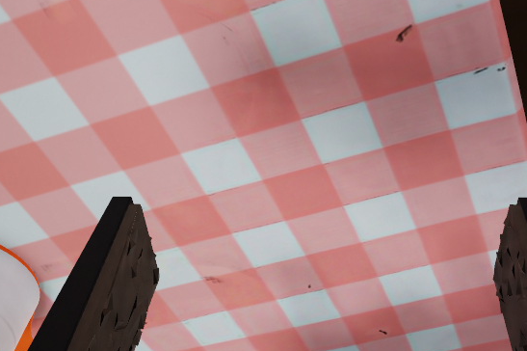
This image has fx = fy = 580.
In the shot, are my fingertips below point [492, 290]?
no
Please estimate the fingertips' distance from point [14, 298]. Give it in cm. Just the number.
26.5
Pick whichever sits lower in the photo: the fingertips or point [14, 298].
point [14, 298]
